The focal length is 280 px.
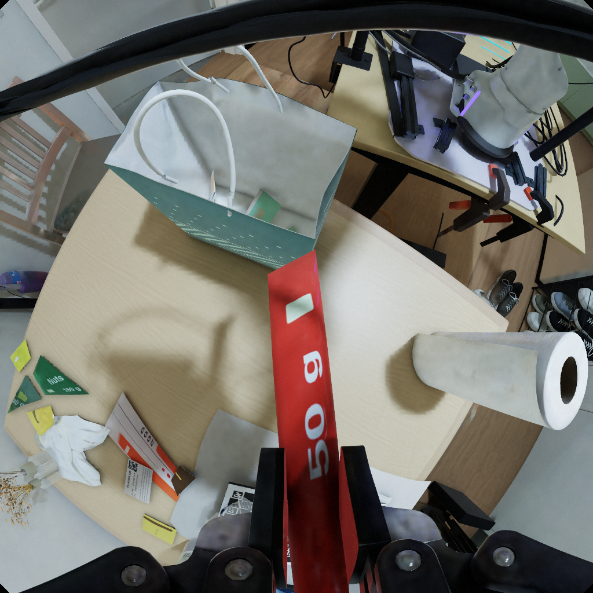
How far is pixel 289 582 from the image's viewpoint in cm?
39.8

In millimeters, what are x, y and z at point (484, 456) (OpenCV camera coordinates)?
(1080, 917, 1203)

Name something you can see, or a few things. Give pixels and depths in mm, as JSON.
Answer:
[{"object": "wooden chair", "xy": [75, 191], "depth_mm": 700}, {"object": "green paper bag", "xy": [188, 133], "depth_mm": 315}, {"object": "dark green packet", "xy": [22, 397], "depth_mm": 407}, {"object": "crumpled white wrapper", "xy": [71, 458], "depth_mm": 401}, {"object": "reed diffuser", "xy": [47, 461], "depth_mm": 365}, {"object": "white paper towel roll", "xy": [518, 378], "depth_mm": 208}]

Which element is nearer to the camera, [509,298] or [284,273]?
[284,273]

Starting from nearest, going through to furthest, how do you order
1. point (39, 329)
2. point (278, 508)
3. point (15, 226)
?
point (278, 508), point (39, 329), point (15, 226)

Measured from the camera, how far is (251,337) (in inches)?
18.01

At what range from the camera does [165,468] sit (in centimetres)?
42.2

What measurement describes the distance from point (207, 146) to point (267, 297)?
10.02 inches

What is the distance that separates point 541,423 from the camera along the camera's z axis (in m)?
0.186

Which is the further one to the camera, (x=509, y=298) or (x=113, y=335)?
(x=509, y=298)

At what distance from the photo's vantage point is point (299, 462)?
0.080 metres

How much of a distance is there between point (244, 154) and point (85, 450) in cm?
64.1

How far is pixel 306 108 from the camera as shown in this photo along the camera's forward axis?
21.2cm

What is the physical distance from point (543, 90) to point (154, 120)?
57.0cm

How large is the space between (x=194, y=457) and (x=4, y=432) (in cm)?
59.9

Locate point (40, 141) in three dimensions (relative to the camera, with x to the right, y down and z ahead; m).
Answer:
(-0.872, -0.529, 0.580)

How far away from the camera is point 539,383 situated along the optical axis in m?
0.191

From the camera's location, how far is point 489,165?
0.463m
